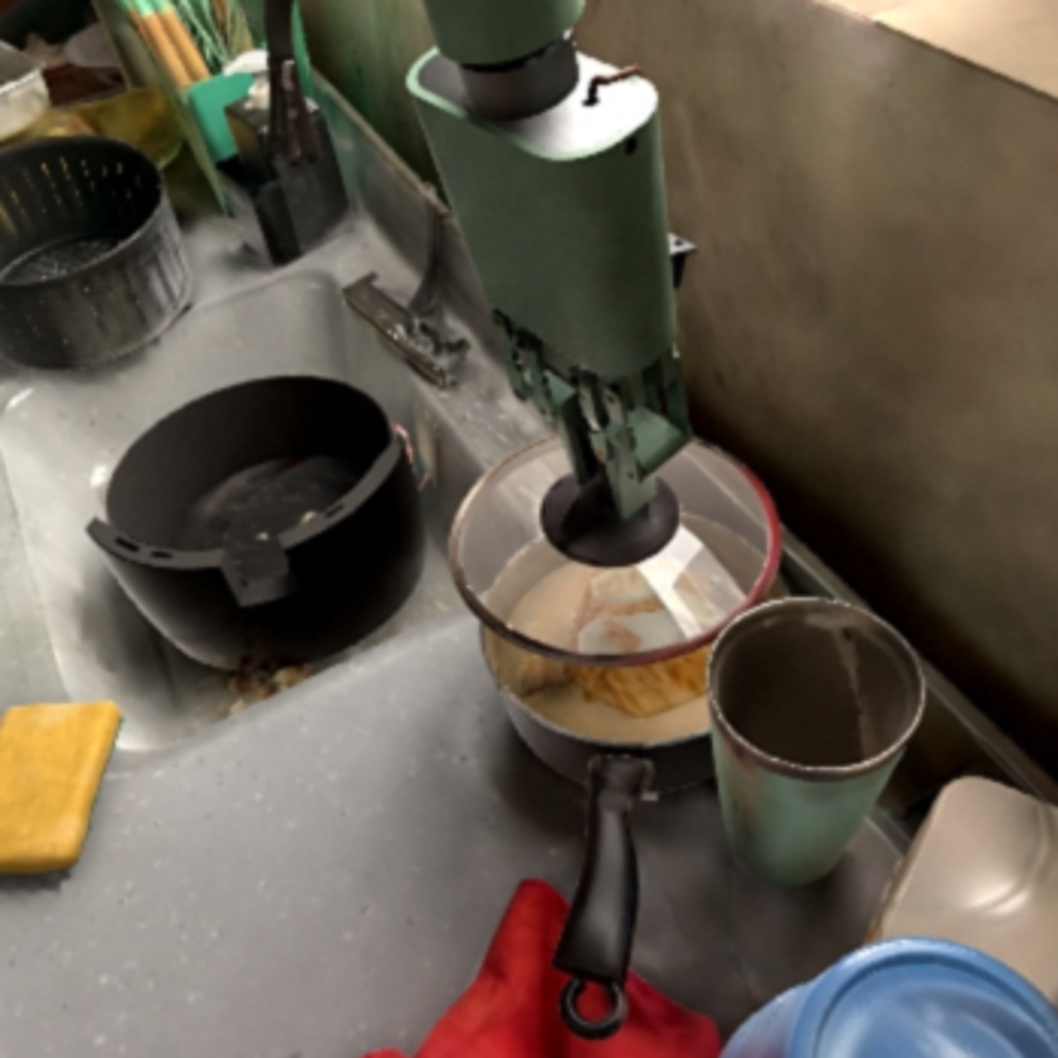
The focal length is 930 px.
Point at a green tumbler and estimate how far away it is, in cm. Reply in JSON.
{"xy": [823, 668], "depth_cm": 44.5}
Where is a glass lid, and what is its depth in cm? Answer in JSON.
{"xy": [598, 580], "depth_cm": 45.6}
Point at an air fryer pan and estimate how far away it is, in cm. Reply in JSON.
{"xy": [292, 516], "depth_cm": 82.7}
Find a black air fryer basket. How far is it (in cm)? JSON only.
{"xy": [147, 234], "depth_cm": 81.2}
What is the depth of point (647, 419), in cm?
40.8
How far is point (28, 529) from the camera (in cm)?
73.5
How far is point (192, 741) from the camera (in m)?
0.591
